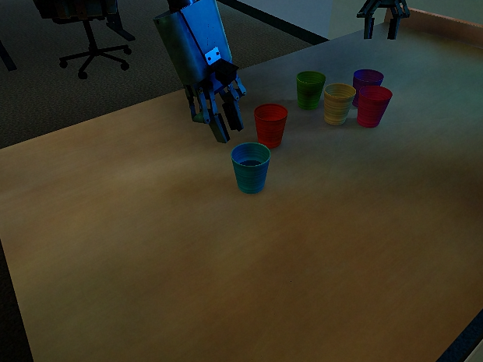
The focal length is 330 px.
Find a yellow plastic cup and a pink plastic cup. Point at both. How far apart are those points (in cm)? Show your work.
Yellow plastic cup: at (333, 107), depth ≈ 82.2 cm
Pink plastic cup: at (372, 108), depth ≈ 80.4 cm
Gap in the image plane ≈ 8.9 cm
Depth gap = 82.2 − 80.4 = 1.8 cm
Straight-line distance = √(gap in the image plane² + depth gap²) = √(8.9² + 1.8²) = 9.1 cm
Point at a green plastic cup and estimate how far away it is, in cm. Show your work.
Position in the image: (309, 88)
Edge pixels: (310, 70), (310, 109)
Size in the image = 109 − 70 = 39 px
True size ≈ 10.5 cm
Depth = focal length × true size / size in the image = 330 × 10.5 / 39 = 88.8 cm
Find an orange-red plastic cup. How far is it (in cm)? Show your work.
Position in the image: (271, 117)
Edge pixels: (271, 103), (271, 148)
Size in the image = 148 − 103 = 45 px
True size ≈ 10.5 cm
Depth = focal length × true size / size in the image = 330 × 10.5 / 45 = 77.0 cm
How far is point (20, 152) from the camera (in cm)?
80.5
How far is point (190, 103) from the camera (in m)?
0.523
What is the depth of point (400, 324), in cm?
48.4
